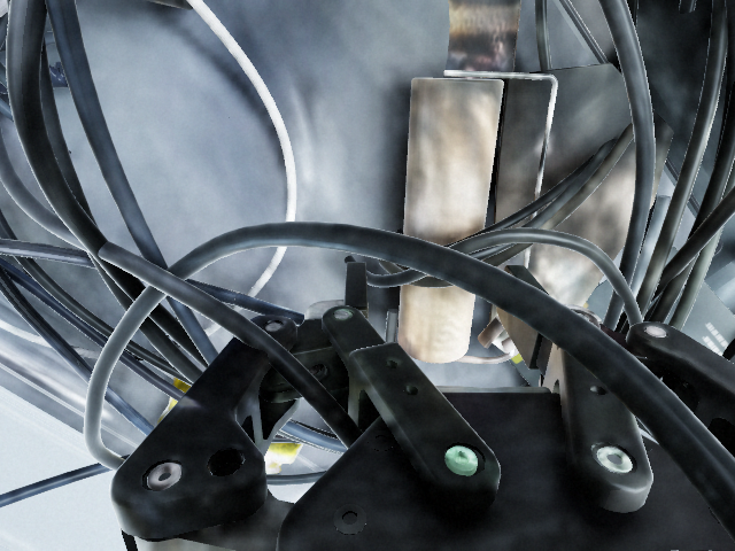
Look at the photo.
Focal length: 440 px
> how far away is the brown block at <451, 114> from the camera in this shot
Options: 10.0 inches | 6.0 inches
6.0 inches
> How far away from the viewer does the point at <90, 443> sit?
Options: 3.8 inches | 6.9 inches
6.9 inches
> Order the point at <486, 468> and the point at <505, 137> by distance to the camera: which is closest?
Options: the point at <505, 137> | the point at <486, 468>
the point at <486, 468>
